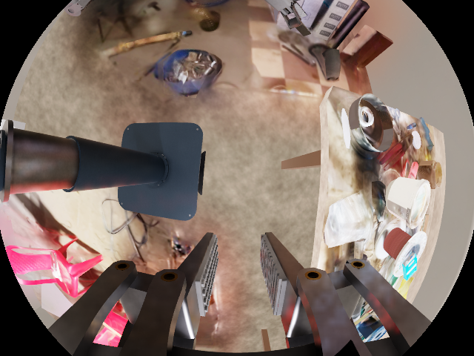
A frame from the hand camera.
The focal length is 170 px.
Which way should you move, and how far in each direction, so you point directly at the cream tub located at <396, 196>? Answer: 36.5 centimeters to the right and 0.3 centimeters up should do it.
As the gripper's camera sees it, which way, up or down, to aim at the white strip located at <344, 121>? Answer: Needs to go up.
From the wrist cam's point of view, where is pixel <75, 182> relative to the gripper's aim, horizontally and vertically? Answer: Shift it 40.9 centimeters to the left and 3.6 centimeters up.
